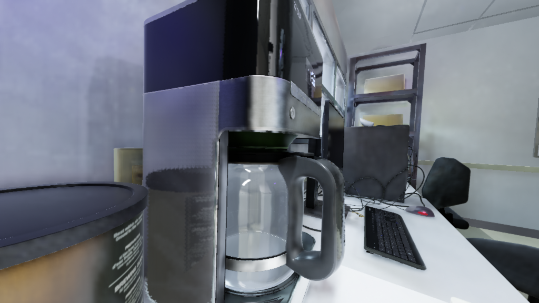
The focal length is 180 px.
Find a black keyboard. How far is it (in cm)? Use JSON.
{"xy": [398, 248], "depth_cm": 57.8}
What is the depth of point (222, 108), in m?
0.160
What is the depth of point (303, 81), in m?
0.193
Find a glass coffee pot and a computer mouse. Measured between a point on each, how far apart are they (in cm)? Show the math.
Glass coffee pot: at (256, 221), depth ≈ 18.9 cm
Computer mouse: at (425, 210), depth ≈ 89.6 cm
Gap across the image ≈ 84.0 cm
Depth gap = 89.6 - 18.9 = 70.7 cm
Total distance = √(gap across the image² + depth gap²) = √(84.0² + 70.7²) = 109.8 cm
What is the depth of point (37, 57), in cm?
21.2
